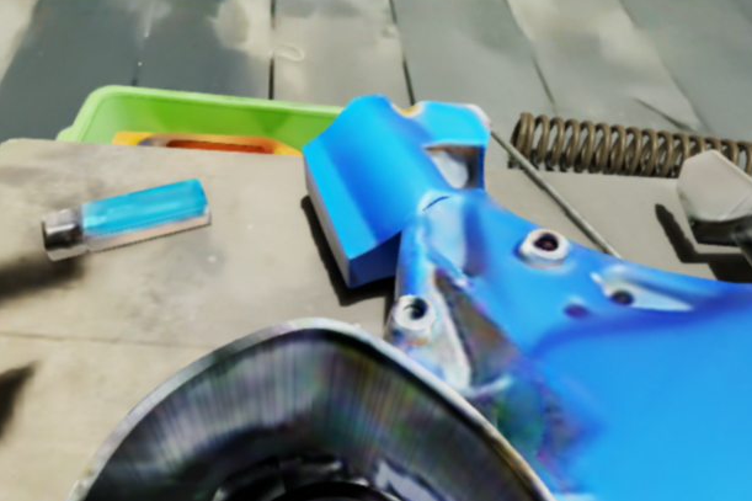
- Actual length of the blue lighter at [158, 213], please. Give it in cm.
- 7.6 cm
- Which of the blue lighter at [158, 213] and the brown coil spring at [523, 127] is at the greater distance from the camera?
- the brown coil spring
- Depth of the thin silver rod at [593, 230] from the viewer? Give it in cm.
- 26.5 cm
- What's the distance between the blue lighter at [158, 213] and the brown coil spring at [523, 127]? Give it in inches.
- 18.4 in
